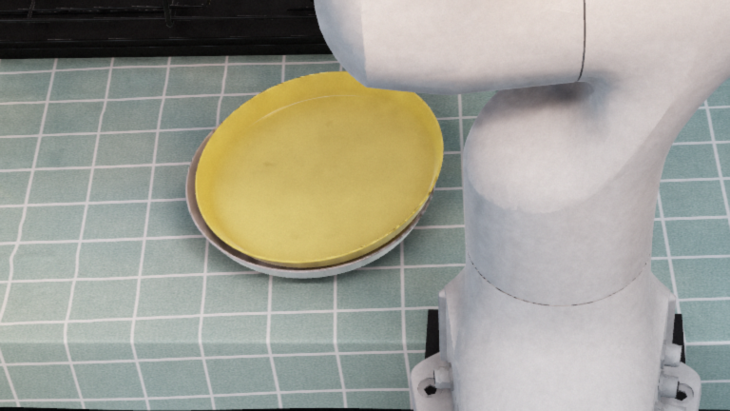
I want to know how far the yellow plate at (x=264, y=168) is from the camera. Answer: About 1.27m
I want to know how far the surface at (x=194, y=67) is from the camera. Answer: About 1.40m
I want to know how far the surface at (x=15, y=112) is from the camera. Answer: About 1.37m
I want to know how far the surface at (x=171, y=48) is from the camera. Answer: About 1.40m
I want to know how far the surface at (x=181, y=306) is from the camera. Answer: About 1.21m
